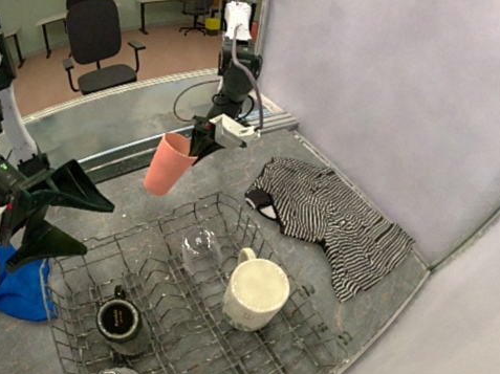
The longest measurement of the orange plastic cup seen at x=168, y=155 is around 6 inches.
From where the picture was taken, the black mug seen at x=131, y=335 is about 13 inches away.
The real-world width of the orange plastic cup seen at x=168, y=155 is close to 3 inches.
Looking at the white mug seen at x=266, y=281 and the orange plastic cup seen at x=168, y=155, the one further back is the orange plastic cup.
